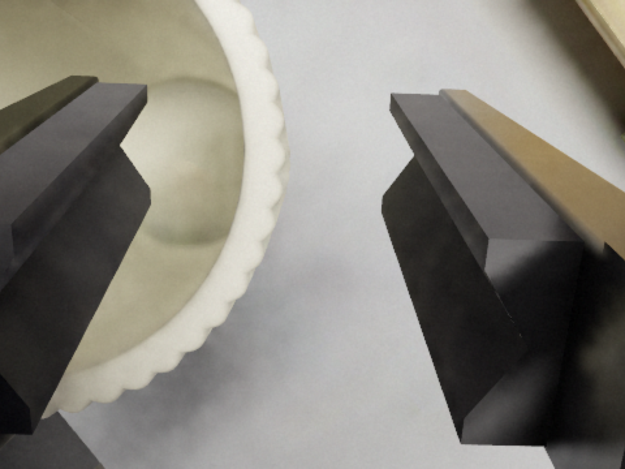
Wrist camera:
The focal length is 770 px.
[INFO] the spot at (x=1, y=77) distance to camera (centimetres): 17.3
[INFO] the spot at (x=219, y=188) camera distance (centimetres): 29.9
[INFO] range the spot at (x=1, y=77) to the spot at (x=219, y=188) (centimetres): 13.2
